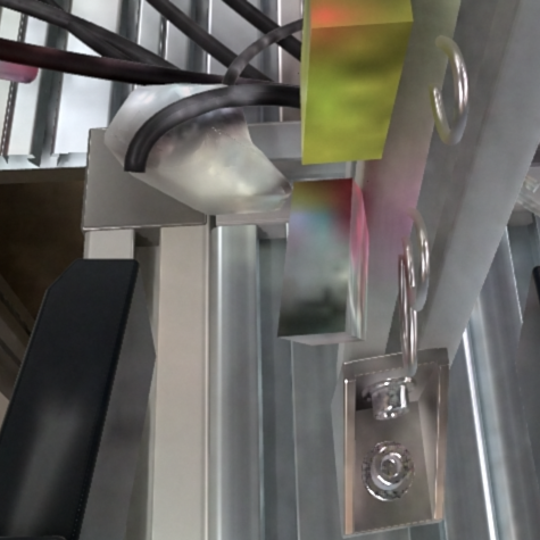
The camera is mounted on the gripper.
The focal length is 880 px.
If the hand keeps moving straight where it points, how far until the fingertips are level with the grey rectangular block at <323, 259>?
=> about 0.029 m
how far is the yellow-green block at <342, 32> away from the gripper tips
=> about 0.032 m
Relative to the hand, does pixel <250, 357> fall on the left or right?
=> left
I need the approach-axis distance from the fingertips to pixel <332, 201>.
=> about 0.040 m
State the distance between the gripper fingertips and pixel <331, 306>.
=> about 0.027 m
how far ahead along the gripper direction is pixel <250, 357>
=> about 0.106 m
